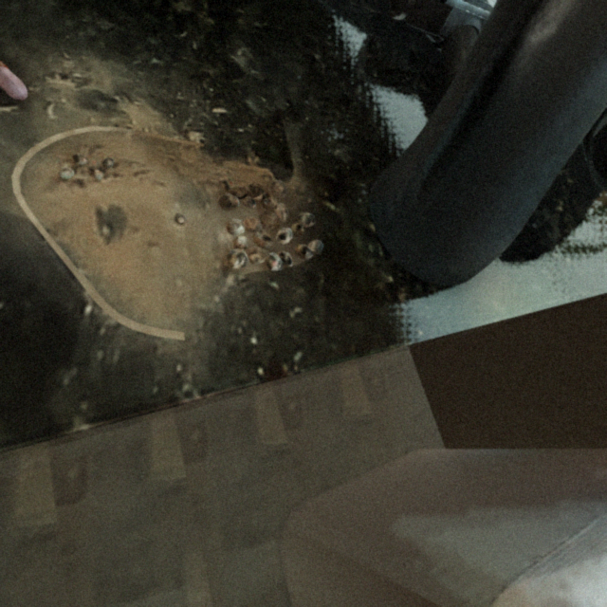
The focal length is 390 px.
- Depth reading at the gray tapered cylinder seen at (467, 168)? Tell me briefly.
- Close to 17.7 cm.
- What depth would a depth sensor at the camera report for the brush seen at (11, 82)? Tell me briefly.
- It's about 18.2 cm away.
- closer one? the spot at (487, 131) / the spot at (72, 144)
Tell me briefly.
- The spot at (487, 131) is closest.
- How far apart, point to point, are the gray tapered cylinder seen at (467, 168) and the brush seen at (11, 82)? Tell me briefly.
- It's about 21.7 cm.
